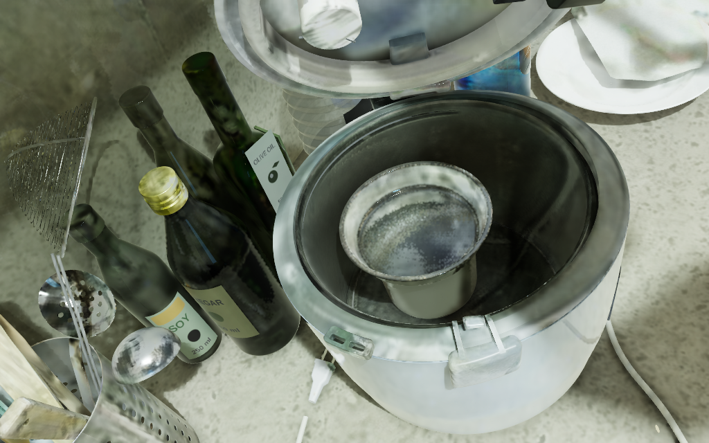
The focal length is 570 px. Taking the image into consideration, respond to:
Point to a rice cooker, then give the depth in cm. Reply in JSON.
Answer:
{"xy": [504, 351], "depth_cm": 35.6}

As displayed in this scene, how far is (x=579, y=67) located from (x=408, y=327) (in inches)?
23.09

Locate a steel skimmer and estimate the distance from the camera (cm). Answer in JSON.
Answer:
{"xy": [73, 279], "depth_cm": 49.2}

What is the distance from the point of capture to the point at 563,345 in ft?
1.313

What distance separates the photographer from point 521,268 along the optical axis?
564 mm

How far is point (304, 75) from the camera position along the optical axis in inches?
18.22

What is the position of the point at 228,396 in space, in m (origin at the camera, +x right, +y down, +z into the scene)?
(-0.136, 0.190, 0.614)

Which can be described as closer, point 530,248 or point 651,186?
point 530,248

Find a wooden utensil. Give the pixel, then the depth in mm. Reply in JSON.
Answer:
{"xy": [44, 423], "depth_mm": 365}

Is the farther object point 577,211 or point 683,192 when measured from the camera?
point 683,192

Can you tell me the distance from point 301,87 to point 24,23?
231 mm

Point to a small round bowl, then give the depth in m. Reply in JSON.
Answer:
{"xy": [405, 237], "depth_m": 0.517}

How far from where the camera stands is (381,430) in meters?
0.552

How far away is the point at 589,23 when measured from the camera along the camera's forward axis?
0.788 m

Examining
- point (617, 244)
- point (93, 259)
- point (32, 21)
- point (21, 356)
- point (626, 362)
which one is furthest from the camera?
point (93, 259)

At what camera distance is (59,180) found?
521 millimetres

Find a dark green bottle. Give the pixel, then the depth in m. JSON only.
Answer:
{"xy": [257, 180], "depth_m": 0.541}

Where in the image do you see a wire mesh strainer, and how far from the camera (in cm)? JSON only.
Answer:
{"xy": [66, 234], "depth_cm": 41.3}

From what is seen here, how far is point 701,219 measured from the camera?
24.16 inches

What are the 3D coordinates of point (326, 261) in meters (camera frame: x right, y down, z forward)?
(-0.026, 0.038, 0.527)

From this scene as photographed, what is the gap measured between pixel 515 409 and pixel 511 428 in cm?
7.4

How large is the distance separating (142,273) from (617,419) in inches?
17.99

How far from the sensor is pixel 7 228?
491 mm
